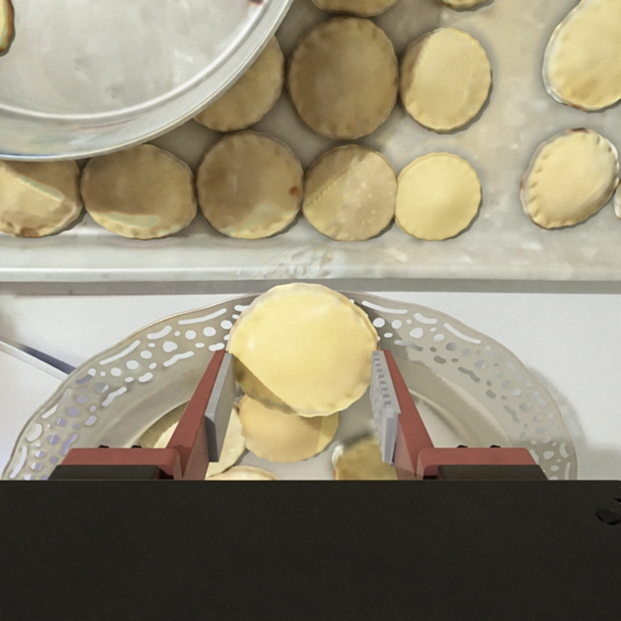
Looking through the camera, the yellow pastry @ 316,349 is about 7in away.
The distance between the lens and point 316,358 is 7in.
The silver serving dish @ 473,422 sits 9in from the camera.
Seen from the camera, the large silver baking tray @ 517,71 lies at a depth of 10in.
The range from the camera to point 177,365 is 8in.
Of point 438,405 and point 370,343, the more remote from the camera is point 438,405.
